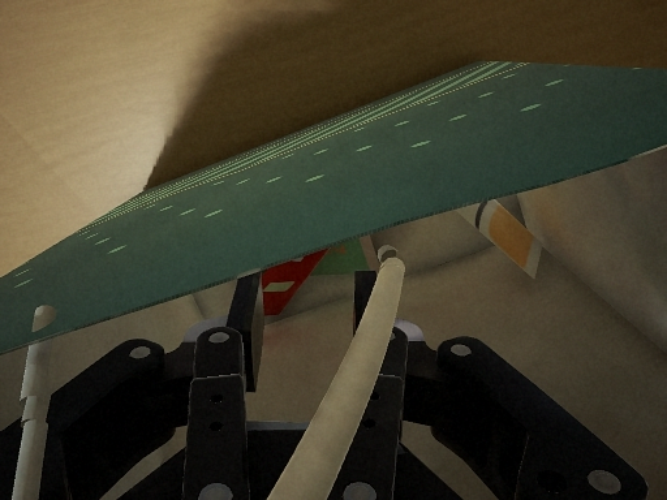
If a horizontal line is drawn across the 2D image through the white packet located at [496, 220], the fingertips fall below it.
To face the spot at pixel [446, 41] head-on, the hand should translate 70 mm to the right and 59 mm up.
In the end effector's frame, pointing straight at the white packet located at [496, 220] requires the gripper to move down.
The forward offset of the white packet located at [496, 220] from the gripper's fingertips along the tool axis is 110 mm.
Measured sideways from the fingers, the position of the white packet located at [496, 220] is 91 mm to the right.
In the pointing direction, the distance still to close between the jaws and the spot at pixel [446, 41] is 179 mm.
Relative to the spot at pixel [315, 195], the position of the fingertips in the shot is lower.
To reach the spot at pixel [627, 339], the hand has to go right.
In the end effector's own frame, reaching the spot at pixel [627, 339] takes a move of 121 mm to the right, 31 mm down and 20 mm forward.
